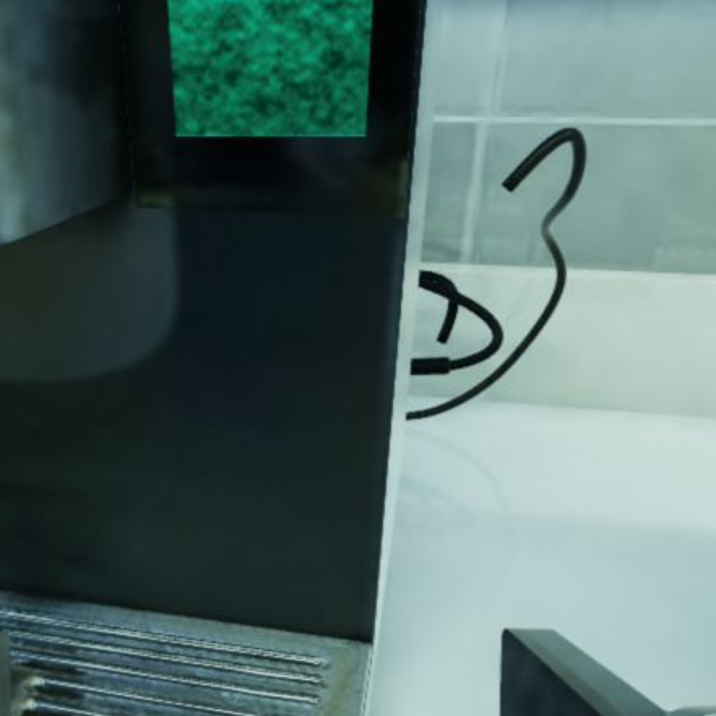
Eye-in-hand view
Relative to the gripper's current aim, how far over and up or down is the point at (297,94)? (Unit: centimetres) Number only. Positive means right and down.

0.9, -13.1

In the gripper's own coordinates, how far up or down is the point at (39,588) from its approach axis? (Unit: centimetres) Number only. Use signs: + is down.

2.7

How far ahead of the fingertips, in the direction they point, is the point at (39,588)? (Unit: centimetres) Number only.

18.9

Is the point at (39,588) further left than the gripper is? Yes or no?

Yes

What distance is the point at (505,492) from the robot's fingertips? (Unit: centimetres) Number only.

37.5

